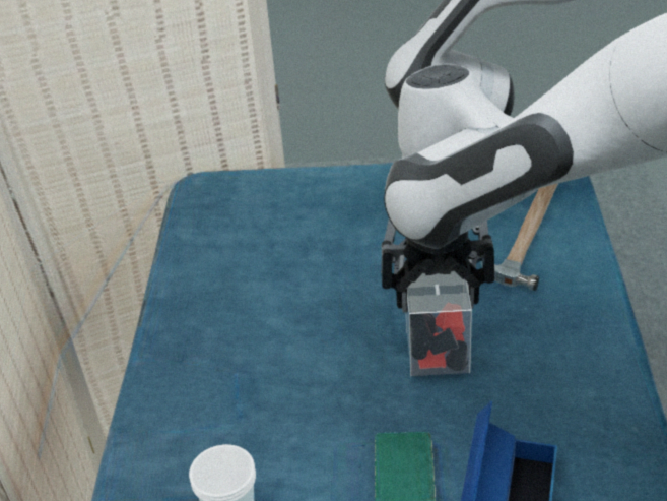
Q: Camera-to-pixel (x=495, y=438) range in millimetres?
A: 1143 mm
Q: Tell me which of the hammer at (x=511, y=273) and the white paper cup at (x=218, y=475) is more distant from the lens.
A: the hammer
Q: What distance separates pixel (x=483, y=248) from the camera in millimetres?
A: 1195 mm
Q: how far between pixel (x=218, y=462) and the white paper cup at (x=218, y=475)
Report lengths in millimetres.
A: 19 mm
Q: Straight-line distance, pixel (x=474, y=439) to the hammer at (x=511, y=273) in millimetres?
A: 366 mm
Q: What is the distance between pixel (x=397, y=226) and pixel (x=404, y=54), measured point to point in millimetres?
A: 386 mm
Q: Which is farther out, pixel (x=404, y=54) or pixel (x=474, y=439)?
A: pixel (x=404, y=54)
